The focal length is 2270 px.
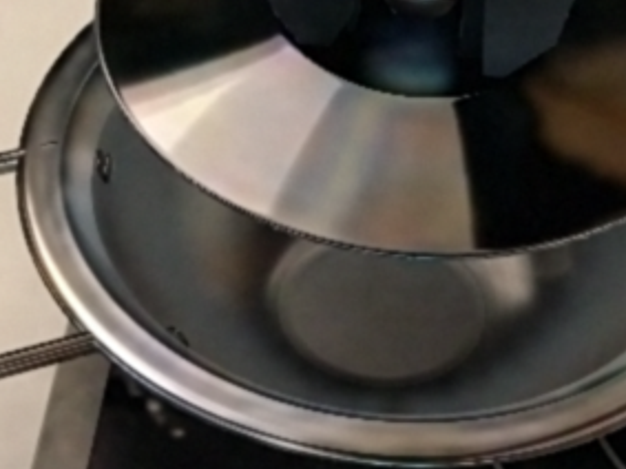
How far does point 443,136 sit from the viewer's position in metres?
0.27

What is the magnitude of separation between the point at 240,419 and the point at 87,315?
2.5 centimetres

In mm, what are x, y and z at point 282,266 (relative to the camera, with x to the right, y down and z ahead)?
(-5, 5, 335)

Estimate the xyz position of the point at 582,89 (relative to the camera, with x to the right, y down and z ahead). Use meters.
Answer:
(0.033, -0.018, 0.281)

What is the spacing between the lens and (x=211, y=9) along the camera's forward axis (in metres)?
0.29

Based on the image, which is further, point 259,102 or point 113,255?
point 113,255

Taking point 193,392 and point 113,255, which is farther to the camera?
point 113,255

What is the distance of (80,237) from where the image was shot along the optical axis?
0.30m

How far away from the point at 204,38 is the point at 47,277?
0.122 feet

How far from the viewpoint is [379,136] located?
27.4cm

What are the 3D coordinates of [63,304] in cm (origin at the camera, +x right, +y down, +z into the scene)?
(-3.2, 0.9, 28.9)

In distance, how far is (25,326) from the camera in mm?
333

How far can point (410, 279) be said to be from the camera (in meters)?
0.34

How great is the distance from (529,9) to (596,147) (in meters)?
0.02

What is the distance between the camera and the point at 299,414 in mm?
278

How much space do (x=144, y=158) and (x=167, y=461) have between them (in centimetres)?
4.5

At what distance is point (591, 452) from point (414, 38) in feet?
0.22

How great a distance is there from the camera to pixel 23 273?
34.0 centimetres

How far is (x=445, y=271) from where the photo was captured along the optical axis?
0.34 metres

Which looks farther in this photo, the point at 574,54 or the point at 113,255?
the point at 113,255
